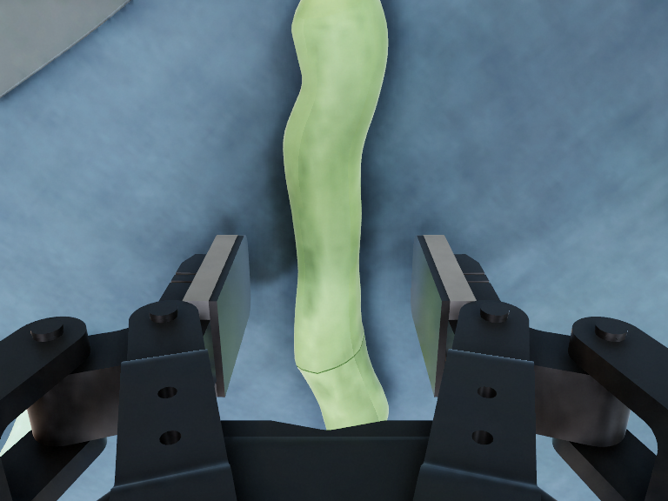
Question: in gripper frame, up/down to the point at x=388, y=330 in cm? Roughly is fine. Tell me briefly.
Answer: Shift 2 centimeters down to line up.

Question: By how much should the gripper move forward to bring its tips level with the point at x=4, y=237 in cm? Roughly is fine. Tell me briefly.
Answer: That'd be 1 centimeter.

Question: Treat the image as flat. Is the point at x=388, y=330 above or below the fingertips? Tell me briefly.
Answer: In the image, the point at x=388, y=330 is below the fingertips.

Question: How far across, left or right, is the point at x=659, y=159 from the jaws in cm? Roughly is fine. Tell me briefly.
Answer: Probably 8 centimeters to the right.

